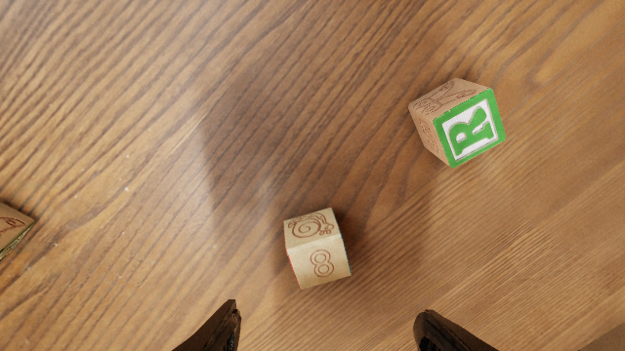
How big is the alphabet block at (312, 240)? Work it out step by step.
True size: about 4.0 cm
Edge pixels: (305, 214), (325, 282)
Apparent size = sqrt((325 - 305)^2 + (282 - 214)^2) = 71 px
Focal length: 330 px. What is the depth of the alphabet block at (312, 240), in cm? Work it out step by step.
Distance = focal length * true size / apparent size = 330 * 4.0 / 71 = 18.6 cm
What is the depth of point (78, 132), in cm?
16.0
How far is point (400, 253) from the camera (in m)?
0.22
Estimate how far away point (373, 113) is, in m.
0.18
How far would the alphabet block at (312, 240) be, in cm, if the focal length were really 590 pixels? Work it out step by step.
Distance = focal length * true size / apparent size = 590 * 4.0 / 71 = 33.2 cm
